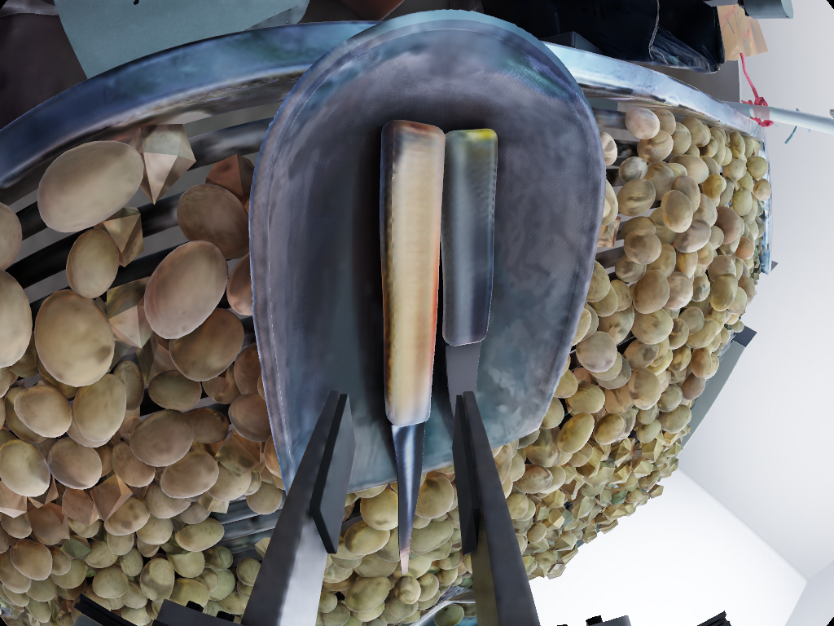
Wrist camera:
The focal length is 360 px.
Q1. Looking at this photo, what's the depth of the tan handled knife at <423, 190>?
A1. Approx. 16.3 centimeters.

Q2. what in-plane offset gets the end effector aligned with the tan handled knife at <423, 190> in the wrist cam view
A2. 0.9 centimeters to the right, then 8.0 centimeters up.

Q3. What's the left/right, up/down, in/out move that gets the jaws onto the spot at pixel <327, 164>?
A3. 3.6 centimeters to the left, then 9.4 centimeters up, then 6.4 centimeters forward.

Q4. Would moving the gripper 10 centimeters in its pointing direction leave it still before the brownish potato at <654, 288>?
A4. Yes.

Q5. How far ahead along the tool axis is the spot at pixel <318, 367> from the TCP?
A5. Approx. 4.8 centimeters.

